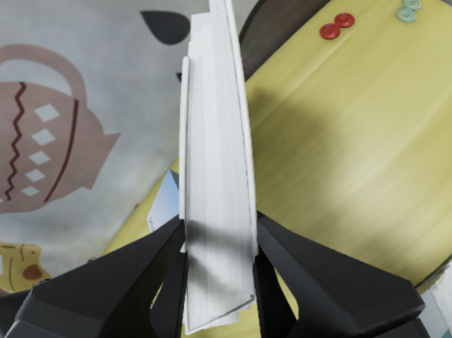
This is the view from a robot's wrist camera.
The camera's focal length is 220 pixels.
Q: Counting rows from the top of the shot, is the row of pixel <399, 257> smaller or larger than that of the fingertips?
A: larger
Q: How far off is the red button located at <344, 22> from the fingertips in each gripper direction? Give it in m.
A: 0.160 metres to the right / 0.155 metres up / 0.179 metres forward
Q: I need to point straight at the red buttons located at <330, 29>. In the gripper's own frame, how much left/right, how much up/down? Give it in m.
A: 0.144 metres to the right / 0.143 metres up
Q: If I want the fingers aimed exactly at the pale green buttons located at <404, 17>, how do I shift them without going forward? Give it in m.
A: 0.220 metres to the right / 0.173 metres up
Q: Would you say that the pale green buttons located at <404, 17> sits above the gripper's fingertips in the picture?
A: yep
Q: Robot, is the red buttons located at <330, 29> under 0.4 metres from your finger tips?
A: yep
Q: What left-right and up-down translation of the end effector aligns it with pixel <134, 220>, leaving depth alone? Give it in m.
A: 0.173 metres to the left / 0.205 metres down
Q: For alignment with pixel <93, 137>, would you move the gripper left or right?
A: left
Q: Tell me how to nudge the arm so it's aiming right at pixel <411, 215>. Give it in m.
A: 0.171 metres to the right / 0.027 metres down
